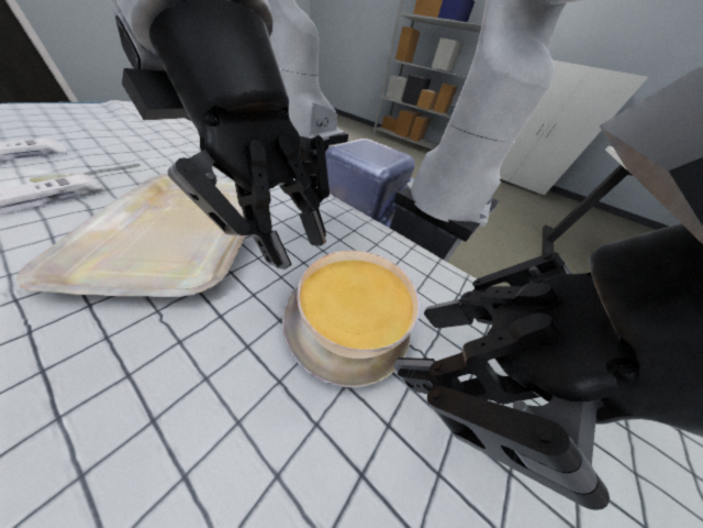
Query: How far off is the surface at [54, 449] from the shallow rectangular tray at pixel [116, 259]?
[a] 82 mm
[b] 185 mm
[c] 123 mm
Result: b
Query: i need the depth for the white folding stand at pixel [80, 184]
[a] 306 mm
[b] 548 mm
Result: a
Query: Is the shallow rectangular tray at pixel [116, 259] less than 100 mm away from where the picture was taken?
[a] Yes
[b] No
Result: b
Query: How far is the surface at [209, 83] from where the picture was taken?
[a] 127 mm
[b] 71 mm
Result: a
Query: Estimate the distance that separates the white folding stand at pixel [80, 184] and the surface at [86, 177]. [mm]
Result: 18 mm.
